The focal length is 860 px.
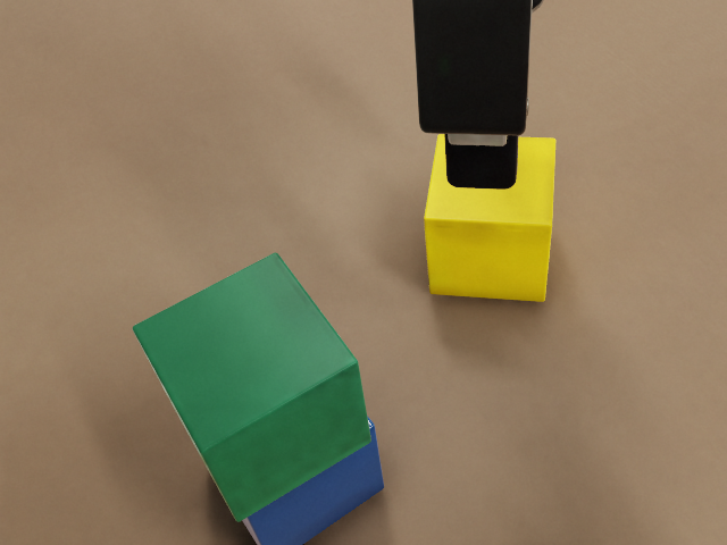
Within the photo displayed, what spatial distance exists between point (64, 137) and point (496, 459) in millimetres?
287

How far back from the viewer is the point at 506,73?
0.20m

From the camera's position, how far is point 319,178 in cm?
41.9

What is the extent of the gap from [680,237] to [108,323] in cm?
25.2

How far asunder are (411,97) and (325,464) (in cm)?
24.4

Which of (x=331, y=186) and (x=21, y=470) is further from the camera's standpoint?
(x=331, y=186)

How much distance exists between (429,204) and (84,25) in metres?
0.30

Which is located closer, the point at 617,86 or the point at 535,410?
the point at 535,410

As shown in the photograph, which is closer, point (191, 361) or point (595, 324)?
point (191, 361)

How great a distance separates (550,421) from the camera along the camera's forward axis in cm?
32.4

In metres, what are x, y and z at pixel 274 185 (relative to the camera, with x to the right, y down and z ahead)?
(-0.044, -0.042, 0.419)

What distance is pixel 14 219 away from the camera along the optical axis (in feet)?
1.38

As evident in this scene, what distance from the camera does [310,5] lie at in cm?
51.3

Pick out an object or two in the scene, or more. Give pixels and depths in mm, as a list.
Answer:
- green block (247, 375): 233 mm

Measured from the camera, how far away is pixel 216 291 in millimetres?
252

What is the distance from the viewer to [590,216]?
38.6 cm

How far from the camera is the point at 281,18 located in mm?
508

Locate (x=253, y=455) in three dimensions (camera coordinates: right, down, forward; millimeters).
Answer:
(-30, 50, 236)
